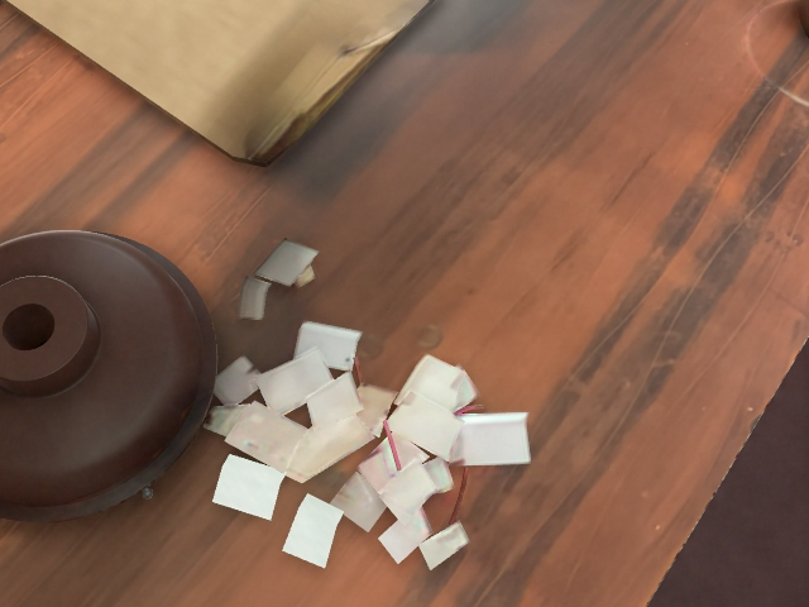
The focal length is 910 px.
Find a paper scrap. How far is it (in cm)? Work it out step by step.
Location: (437, 554)
Edge pixels: (424, 557), (465, 532)
Size in pixels = sqrt((465 - 424)^2 + (557 - 532)^2) = 48 px
Actual size: about 2.1 cm
Depth = focal length * actual size / size in pixels = 910 * 2.1 / 48 = 39.8 cm
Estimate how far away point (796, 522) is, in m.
0.900
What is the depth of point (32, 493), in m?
0.378
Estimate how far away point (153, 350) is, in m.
0.396
